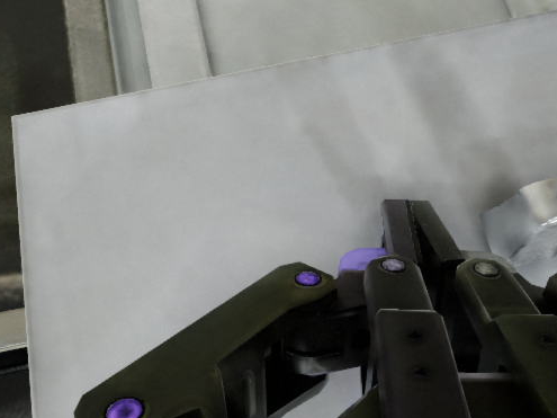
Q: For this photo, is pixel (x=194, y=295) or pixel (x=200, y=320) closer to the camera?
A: pixel (x=200, y=320)
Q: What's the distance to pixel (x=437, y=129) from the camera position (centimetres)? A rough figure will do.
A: 19
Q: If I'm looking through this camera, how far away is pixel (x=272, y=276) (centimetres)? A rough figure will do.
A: 12
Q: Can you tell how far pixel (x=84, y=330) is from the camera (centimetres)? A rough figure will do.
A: 17
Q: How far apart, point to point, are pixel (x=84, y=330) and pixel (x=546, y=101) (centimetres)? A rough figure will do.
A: 16
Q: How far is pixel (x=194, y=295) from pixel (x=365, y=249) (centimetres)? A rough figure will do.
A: 6
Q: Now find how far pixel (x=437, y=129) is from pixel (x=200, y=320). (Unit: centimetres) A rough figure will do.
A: 12
